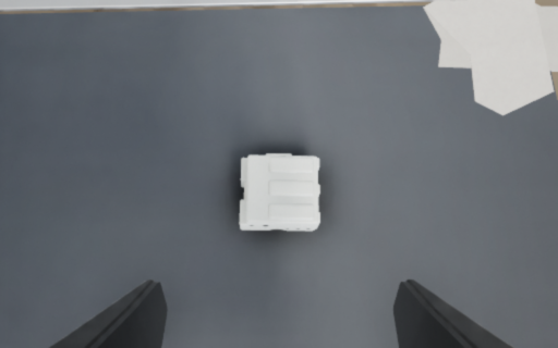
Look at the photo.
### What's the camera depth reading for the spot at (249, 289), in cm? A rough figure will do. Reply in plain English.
Close to 17 cm.

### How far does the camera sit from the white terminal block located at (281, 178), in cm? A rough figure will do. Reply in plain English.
17 cm, roughly.

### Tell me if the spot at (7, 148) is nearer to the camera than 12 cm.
nope

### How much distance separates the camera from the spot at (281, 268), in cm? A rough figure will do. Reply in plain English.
I'd estimate 18 cm.

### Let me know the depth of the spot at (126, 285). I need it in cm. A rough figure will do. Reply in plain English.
The depth is 17 cm.

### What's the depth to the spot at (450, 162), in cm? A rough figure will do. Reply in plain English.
Looks like 19 cm.

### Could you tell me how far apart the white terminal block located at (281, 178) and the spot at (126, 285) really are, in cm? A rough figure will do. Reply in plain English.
I get 6 cm.

